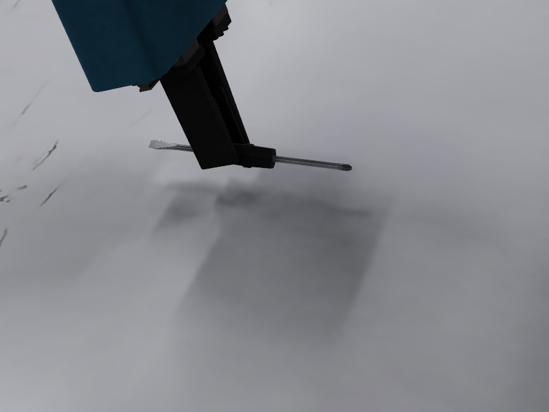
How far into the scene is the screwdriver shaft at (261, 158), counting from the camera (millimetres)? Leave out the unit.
741
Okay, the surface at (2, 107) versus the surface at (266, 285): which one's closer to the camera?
surface at (266, 285)
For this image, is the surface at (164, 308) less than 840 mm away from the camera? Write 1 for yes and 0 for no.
1
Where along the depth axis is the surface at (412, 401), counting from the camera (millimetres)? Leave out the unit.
593
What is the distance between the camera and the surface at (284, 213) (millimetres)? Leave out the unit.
734
